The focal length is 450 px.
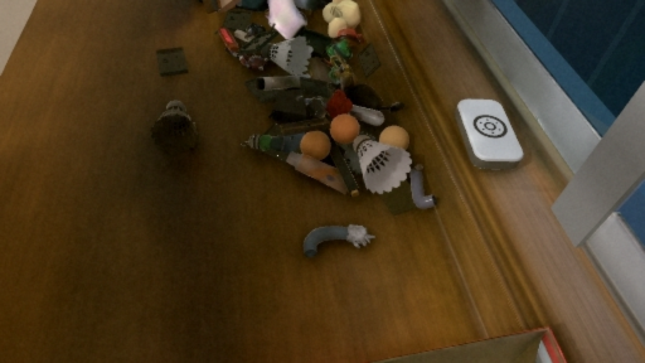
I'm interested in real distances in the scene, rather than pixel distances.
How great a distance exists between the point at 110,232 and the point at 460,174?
377 millimetres

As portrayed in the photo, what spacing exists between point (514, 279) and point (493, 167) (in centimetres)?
12.3

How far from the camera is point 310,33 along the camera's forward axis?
0.767 meters

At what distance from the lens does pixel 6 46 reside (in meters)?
1.563

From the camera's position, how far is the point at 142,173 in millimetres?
544

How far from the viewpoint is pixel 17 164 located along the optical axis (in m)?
0.541

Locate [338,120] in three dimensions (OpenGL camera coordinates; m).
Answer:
(0.020, 0.077, -0.566)

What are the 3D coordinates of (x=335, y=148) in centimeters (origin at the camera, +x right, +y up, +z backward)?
(1.7, 4.3, -56.9)

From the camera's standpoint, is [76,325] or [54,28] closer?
[76,325]

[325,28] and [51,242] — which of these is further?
[325,28]

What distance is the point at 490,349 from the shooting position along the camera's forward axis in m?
0.330

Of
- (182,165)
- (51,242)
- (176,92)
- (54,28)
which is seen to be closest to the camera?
(51,242)

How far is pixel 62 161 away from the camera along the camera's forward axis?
1.798 feet

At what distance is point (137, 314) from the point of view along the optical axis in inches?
16.89

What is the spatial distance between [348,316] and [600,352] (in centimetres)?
21.1

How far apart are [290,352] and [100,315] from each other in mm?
185

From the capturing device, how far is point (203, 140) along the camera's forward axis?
0.587 metres
